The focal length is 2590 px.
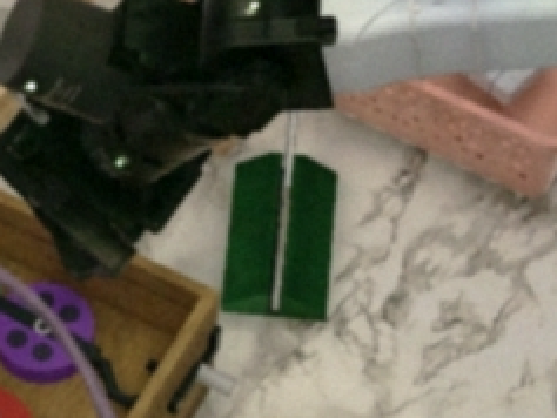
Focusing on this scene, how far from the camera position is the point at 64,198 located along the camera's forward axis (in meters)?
1.414

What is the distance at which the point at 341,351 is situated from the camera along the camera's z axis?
165.4cm

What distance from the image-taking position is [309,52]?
4.137ft

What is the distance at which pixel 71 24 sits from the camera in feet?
4.251

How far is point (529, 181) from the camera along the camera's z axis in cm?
170.1

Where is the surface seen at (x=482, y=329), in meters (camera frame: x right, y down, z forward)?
(0.131, 0.078, 1.668)

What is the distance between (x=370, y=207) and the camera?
171.3 cm

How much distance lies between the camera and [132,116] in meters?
1.345

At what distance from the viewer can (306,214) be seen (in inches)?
66.15

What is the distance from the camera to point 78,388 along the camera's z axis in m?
1.569

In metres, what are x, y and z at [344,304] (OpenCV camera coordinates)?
(0.042, 0.061, 1.672)

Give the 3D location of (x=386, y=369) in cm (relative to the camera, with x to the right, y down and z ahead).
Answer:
(6.8, 10.2, 164.8)

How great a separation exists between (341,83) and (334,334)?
40.1 centimetres
